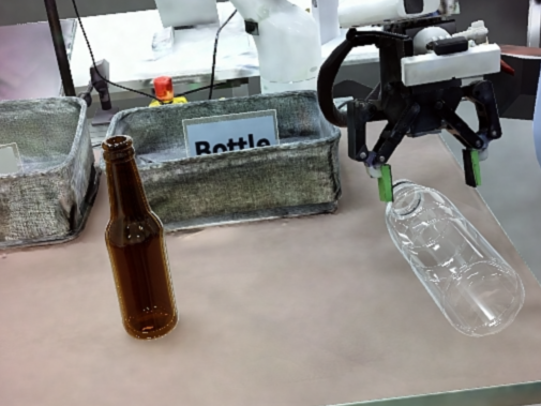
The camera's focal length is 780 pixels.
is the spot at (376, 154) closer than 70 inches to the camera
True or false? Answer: True.
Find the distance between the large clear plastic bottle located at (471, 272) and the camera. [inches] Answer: 26.0 inches.
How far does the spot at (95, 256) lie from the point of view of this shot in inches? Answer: 34.7 inches.
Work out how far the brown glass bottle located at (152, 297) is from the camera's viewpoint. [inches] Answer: 27.9 inches.
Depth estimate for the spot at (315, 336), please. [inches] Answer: 28.1 inches.
